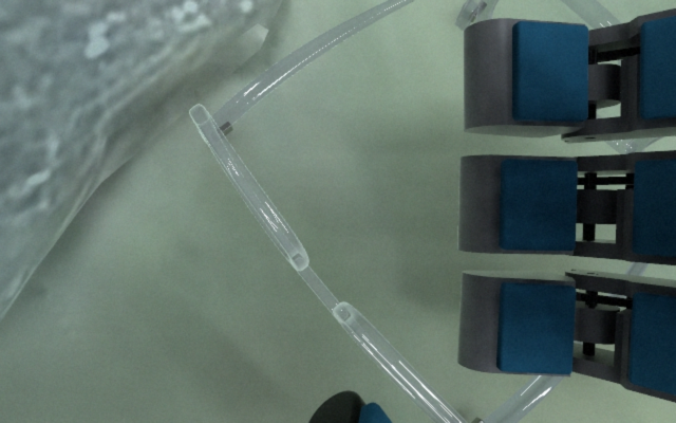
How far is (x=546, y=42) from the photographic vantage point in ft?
0.342

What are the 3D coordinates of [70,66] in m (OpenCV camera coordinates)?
(-0.075, -0.041, 0.129)

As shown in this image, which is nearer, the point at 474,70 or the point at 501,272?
the point at 474,70

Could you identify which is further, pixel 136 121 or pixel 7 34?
pixel 136 121

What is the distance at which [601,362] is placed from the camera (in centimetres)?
12.1

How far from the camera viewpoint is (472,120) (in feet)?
0.358

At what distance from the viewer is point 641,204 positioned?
10.7cm

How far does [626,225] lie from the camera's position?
0.370 feet

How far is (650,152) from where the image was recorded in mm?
108

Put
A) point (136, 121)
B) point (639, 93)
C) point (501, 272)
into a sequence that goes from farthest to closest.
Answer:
point (136, 121)
point (501, 272)
point (639, 93)

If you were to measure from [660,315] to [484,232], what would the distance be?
0.043 meters

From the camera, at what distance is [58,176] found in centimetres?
14.1

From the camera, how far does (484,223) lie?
114 mm

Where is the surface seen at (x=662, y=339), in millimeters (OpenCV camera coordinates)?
(75, 29, 106)

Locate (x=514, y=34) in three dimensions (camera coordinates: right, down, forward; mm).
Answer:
(40, -40, 104)

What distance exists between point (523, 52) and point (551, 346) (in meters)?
0.071

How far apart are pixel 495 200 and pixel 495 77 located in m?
0.029

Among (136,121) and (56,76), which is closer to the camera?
(56,76)

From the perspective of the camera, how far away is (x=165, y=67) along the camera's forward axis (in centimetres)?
16.2

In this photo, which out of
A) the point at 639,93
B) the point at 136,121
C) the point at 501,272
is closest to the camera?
the point at 639,93

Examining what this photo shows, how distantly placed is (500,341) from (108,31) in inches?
5.47

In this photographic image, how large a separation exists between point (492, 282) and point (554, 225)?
20mm
